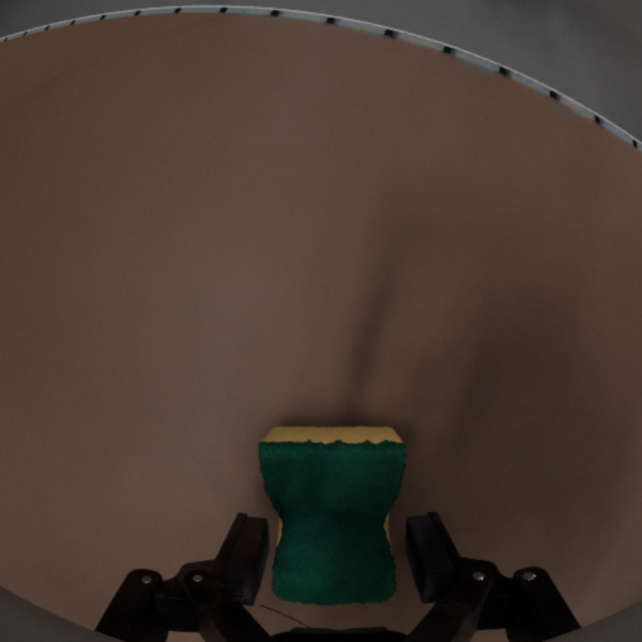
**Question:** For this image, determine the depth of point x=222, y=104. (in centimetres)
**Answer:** 18.4

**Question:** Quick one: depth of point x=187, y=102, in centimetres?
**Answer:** 18.5

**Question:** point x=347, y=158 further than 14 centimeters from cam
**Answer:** Yes.

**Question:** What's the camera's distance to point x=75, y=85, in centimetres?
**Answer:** 18.9

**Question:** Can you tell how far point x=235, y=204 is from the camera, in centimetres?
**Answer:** 18.5

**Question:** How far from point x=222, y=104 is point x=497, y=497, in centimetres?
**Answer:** 28.7

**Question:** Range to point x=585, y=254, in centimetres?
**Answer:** 17.8

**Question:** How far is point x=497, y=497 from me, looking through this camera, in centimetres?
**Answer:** 18.3

